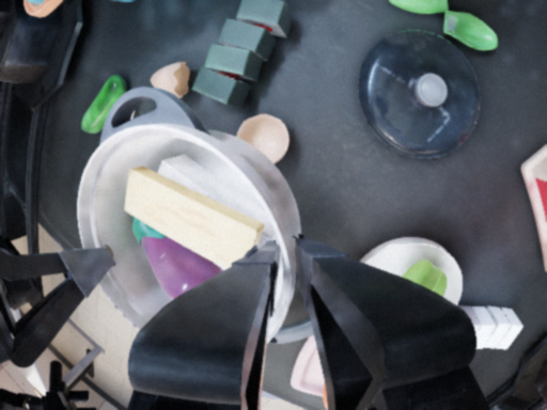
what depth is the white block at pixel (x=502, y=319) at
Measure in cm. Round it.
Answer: 21 cm
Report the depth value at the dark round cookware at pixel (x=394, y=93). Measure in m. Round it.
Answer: 0.19 m
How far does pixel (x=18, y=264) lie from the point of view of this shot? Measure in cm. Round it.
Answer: 8 cm
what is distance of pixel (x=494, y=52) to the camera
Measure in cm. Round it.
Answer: 17 cm
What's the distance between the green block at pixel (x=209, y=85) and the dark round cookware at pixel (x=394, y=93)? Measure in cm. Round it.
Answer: 15 cm
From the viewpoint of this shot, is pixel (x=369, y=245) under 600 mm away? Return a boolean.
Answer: true
